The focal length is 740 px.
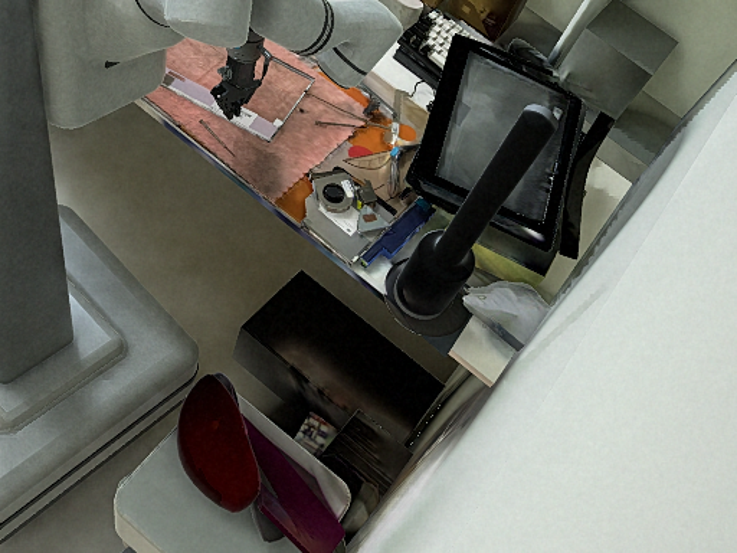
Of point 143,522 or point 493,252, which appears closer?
point 143,522

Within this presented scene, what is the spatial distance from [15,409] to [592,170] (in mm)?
1211

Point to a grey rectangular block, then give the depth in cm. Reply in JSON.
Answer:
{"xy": [624, 41], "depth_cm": 144.3}

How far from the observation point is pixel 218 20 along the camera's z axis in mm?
703

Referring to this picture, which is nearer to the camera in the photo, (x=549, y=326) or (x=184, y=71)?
(x=549, y=326)

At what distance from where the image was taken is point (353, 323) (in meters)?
1.839

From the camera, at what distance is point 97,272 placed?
1.588 meters

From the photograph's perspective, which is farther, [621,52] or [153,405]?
[153,405]

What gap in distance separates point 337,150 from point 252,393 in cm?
77.2

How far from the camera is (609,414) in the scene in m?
0.503

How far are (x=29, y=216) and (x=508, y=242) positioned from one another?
2.491 ft

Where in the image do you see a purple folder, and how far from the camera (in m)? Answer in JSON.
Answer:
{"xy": [292, 501], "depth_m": 1.202}

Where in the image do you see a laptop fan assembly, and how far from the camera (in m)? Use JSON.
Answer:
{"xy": [337, 199], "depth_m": 1.275}

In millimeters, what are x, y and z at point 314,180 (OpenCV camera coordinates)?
(-93, -164, 1278)

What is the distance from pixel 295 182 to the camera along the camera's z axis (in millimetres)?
1296

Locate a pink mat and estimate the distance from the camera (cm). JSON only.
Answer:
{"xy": [281, 156], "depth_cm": 131.6}

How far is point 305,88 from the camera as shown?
1417mm

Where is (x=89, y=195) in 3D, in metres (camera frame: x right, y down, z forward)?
(-0.762, -0.223, 2.038)

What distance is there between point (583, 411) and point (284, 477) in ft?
2.507

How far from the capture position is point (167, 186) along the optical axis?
2.121 meters

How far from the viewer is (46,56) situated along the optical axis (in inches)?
33.56
